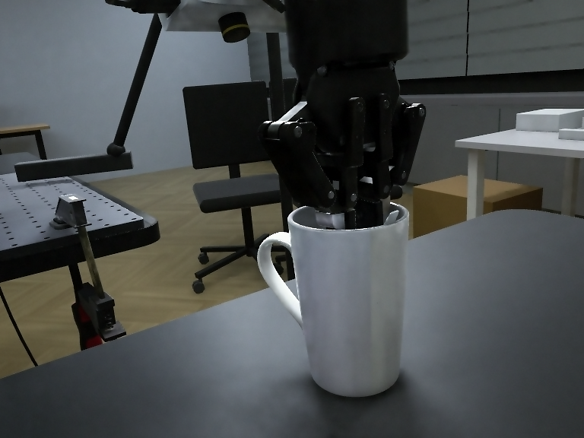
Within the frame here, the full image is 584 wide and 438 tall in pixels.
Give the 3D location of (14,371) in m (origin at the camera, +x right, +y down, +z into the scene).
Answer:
(-1.048, 0.575, 1.799)

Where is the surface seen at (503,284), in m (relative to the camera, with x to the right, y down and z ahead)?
(0.221, 0.068, 0.497)

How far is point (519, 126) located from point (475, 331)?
1581 mm

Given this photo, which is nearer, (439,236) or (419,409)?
(419,409)

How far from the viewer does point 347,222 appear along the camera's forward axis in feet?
1.009

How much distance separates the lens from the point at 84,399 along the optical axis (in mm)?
364

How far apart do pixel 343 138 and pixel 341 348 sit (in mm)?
143

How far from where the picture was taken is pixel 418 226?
2.245m

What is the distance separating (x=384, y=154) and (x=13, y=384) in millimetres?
348

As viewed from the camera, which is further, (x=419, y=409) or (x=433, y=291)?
(x=433, y=291)

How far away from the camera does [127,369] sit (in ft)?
1.310

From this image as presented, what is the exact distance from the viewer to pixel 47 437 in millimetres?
326

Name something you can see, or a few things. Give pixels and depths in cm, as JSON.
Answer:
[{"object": "white mug", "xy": [364, 362], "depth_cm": 32.9}, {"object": "white box", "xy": [557, 116], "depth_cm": 164.2}, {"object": "small white block", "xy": [579, 135], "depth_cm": 146.0}]

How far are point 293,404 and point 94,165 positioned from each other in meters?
0.642

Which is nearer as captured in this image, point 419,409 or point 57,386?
point 419,409

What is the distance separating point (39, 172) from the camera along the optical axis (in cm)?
81.1

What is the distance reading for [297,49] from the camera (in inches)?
10.91

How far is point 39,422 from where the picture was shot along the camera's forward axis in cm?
34.2
